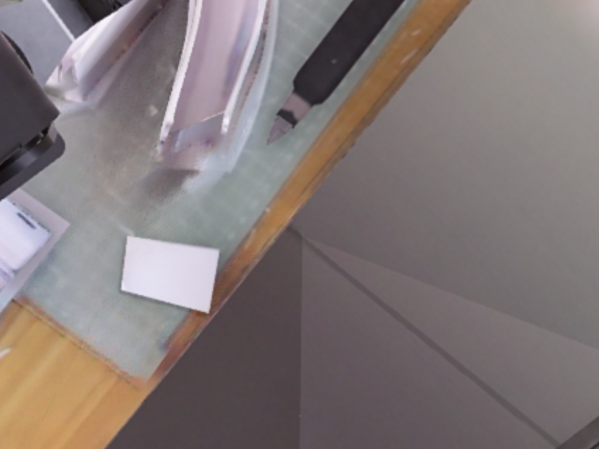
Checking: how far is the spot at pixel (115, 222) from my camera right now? The z-distance from the camera to the spot at pixel (115, 222) is 1.26 m.
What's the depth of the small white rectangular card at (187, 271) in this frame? The range from the camera to the small white rectangular card at (187, 271) is 1.25 m.
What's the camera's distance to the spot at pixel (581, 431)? Looking through the camera, the spot at pixel (581, 431) is about 1.93 m away.
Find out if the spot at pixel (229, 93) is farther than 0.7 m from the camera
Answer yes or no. yes
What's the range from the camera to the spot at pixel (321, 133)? The spot at pixel (321, 133) appears at a camera distance of 1.27 m.
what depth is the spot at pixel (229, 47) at The distance from the camera to the spot at pixel (229, 47) is 1.27 m.
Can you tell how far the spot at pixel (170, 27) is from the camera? The distance between the lens and the spot at pixel (170, 27) is 1.28 m.
